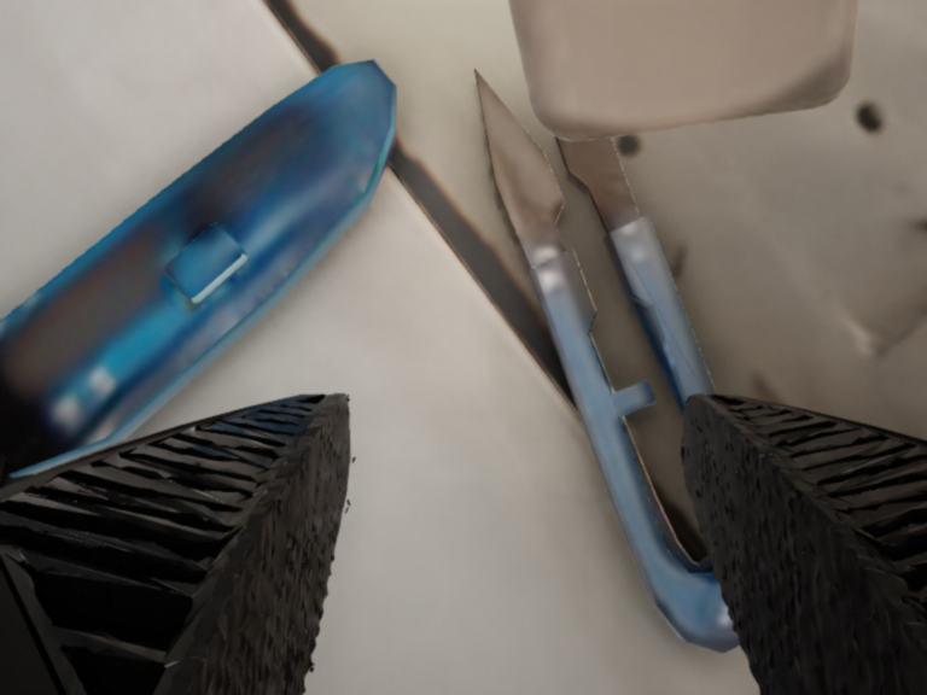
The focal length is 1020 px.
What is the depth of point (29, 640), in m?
0.069
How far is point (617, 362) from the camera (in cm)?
17.4
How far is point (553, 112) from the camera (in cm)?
8.0
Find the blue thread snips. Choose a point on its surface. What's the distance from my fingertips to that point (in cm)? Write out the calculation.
Where the fingertips would meet: pixel (516, 421), depth: about 13.1 cm
Blue thread snips: pixel (639, 508), depth: about 16.4 cm
Ahead = object depth - fingertip depth = 16.4 - 13.1 = 3.3 cm
Right of the fingertips: about 2.1 cm
Down from the fingertips: about 1.6 cm
Straight-line distance = sqrt(ahead^2 + right^2 + down^2) = sqrt(3.3^2 + 2.1^2 + 1.6^2) = 4.2 cm
